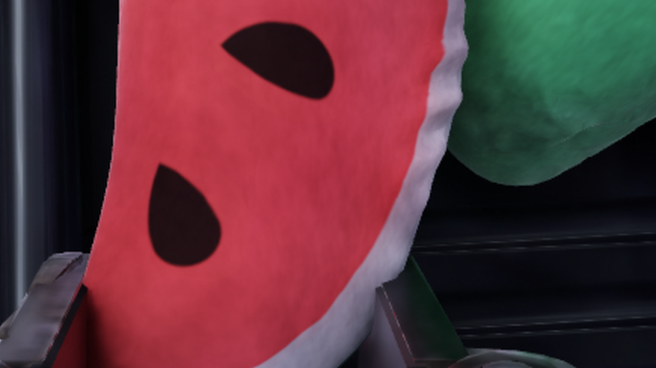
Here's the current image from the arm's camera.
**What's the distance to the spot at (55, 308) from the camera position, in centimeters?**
Approximately 10.4 centimeters.

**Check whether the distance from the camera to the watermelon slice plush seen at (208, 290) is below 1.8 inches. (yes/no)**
No.

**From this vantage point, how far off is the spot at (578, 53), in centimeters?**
Approximately 15.1 centimeters.

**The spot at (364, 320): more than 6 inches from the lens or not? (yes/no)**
No.

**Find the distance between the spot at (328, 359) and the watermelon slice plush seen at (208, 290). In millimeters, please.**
Approximately 17 millimeters.

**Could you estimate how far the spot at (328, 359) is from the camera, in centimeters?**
Approximately 11.3 centimeters.

